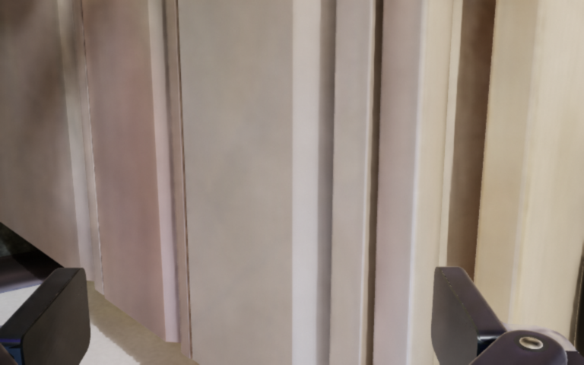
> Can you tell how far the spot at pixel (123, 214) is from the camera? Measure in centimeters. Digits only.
45.3
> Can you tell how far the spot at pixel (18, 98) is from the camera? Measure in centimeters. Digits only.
59.1
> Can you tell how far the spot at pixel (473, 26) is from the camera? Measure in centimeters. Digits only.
25.5
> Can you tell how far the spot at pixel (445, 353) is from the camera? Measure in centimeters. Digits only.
13.7
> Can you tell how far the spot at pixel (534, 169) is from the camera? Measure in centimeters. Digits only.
23.1
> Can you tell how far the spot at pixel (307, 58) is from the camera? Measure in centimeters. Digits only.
28.4
